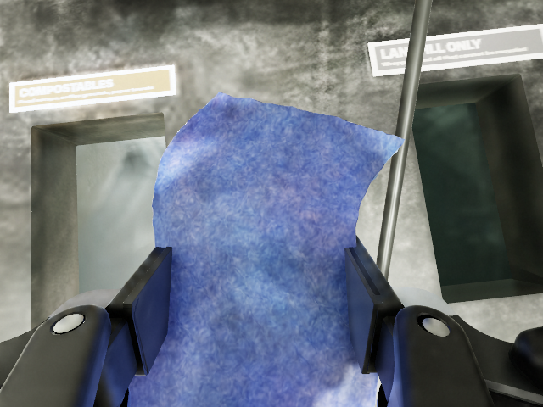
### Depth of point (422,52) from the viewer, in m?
0.149 m, roughly.

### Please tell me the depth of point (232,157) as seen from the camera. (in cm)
The camera is 8.1 cm from point (232,157).

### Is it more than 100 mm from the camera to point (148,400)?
no

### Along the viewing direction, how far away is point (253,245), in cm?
Around 7.6 cm.

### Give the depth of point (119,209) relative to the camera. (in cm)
Point (119,209) sits about 51.6 cm away.

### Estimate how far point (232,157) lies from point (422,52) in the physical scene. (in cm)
My estimate is 14.2 cm.

